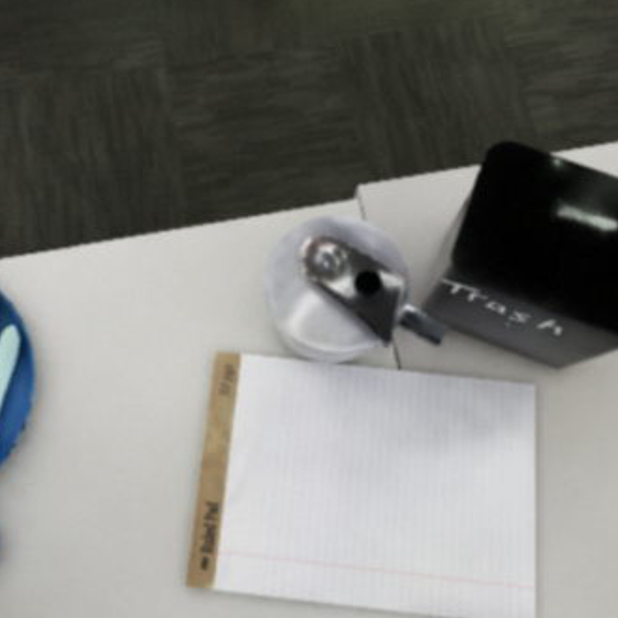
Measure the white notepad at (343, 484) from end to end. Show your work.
Actual size ~ 31.1 cm
Edge pixels: (199, 468), (535, 506)
Apparent size = sqrt((535 - 199)**2 + (506 - 468)**2) = 338 px
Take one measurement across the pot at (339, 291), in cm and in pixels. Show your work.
Actual size ~ 12.6 cm
Edge pixels: (297, 225), (374, 345)
Apparent size = sqrt((374 - 297)**2 + (345 - 225)**2) = 143 px
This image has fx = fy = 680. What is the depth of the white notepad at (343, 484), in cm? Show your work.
Depth = focal length * actual size / apparent size = 680 * 31.1 / 338 = 62.6 cm
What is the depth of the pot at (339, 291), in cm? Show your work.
Depth = focal length * actual size / apparent size = 680 * 12.6 / 143 = 59.9 cm
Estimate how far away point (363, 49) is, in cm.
199.3
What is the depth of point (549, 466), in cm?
63.8
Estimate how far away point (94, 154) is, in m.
1.901
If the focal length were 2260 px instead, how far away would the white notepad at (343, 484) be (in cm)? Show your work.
Depth = focal length * actual size / apparent size = 2260 * 31.1 / 338 = 207.9 cm
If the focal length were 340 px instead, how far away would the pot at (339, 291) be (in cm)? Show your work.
Depth = focal length * actual size / apparent size = 340 * 12.6 / 143 = 30.0 cm
